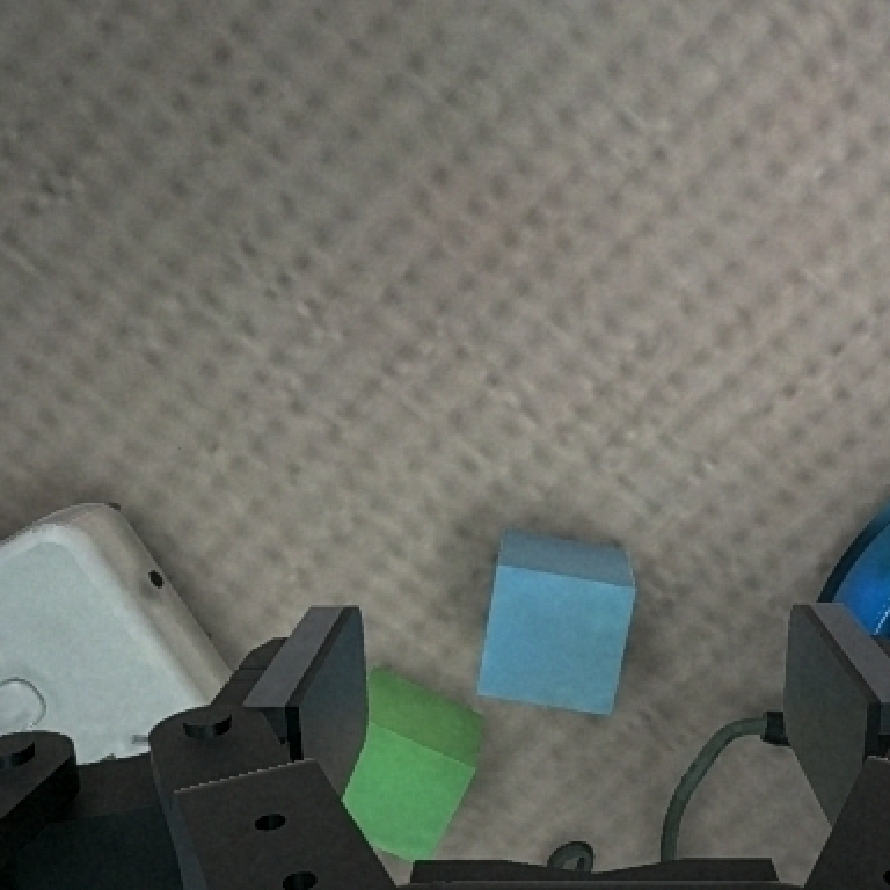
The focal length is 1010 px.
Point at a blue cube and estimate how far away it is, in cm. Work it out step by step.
Pixel: (568, 664)
Endpoints: (544, 704), (573, 540)
Span in the image = sqrt((573 - 544)**2 + (704 - 540)**2) = 167 px
True span ~ 4.6 cm
Distance = focal length * true span / span in the image = 1010 * 4.6 / 167 = 27.8 cm
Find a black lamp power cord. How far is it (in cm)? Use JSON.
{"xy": [670, 842], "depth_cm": 28.9}
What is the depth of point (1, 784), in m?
0.096
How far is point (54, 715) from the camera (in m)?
0.267
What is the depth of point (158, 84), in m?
0.248
